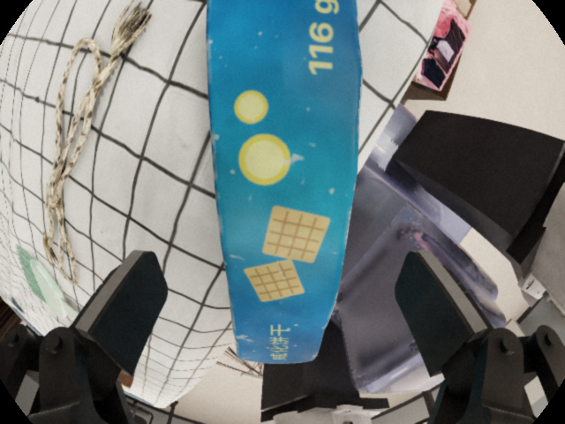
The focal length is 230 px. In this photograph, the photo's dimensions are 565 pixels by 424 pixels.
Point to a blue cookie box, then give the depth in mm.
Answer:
(300, 109), 62 mm

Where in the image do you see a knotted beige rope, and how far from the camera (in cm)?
[119, 35], 7.4 cm

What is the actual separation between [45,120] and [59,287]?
0.218 meters

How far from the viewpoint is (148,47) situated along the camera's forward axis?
3.47 inches

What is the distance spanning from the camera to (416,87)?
18.78 inches

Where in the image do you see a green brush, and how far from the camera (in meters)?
(56, 302), 0.181 meters

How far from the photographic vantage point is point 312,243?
0.081 meters

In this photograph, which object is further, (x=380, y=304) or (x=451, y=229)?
(x=451, y=229)

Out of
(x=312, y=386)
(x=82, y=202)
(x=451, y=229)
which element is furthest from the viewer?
(x=451, y=229)

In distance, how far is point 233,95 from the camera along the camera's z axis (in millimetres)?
61

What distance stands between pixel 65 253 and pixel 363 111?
29.1 cm

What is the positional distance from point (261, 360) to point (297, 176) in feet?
0.427

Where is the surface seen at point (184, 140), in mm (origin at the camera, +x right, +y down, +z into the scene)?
(-53, -39, 110)

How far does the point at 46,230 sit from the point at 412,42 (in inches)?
13.52

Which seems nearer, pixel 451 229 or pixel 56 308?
pixel 56 308

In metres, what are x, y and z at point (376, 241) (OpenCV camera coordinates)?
(0.148, 0.047, 0.333)

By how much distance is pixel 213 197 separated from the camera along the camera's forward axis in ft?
0.412

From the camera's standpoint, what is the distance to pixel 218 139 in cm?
6.6

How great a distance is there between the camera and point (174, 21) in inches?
3.20

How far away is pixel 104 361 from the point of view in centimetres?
3.5
